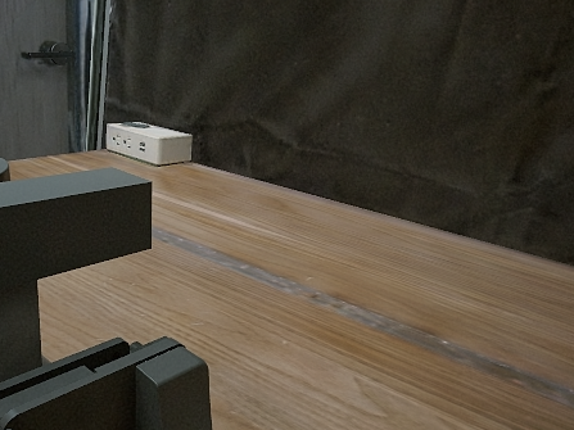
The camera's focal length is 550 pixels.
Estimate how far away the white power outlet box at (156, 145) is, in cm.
96.7
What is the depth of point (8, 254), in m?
0.160
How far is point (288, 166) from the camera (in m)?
0.827
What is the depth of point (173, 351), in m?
0.178
